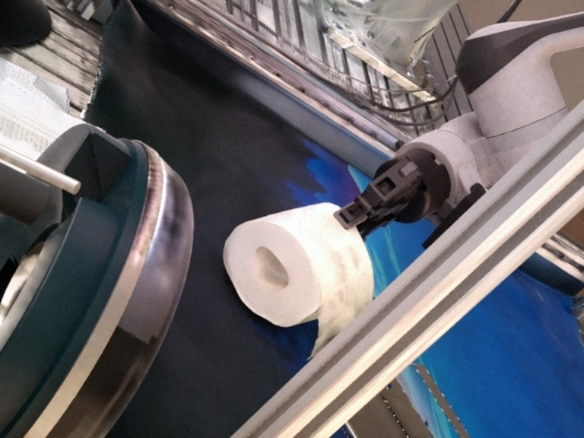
- How far away does the white toilet paper at pixel (274, 280) sit from the point where this was shot? [mm] Use a full sentence.
- The camera sees the white toilet paper at pixel (274, 280) at a depth of 1160 millimeters.
- Depth estimate for the surface at (251, 244), please. [mm] Use a full sentence.
- From where the picture was taken, the surface at (251, 244) is about 1151 millimeters away.
- Work out how far the paper sheet at pixel (53, 99) is from the white toilet paper at pixel (274, 280). [mm] Use a full sentence.
- The Euclidean distance from the paper sheet at pixel (53, 99) to the white toilet paper at pixel (274, 280) measures 289 millimeters.
- What distance separates the paper sheet at pixel (53, 99) from the camera? [mm] Use a full sentence.
- The estimated depth of the paper sheet at pixel (53, 99) from the camera is 1194 millimeters.
- Estimate depth: the surface at (501, 37). [mm] Use a full sentence.
- The distance from the camera to the surface at (501, 37) is 1285 millimeters.
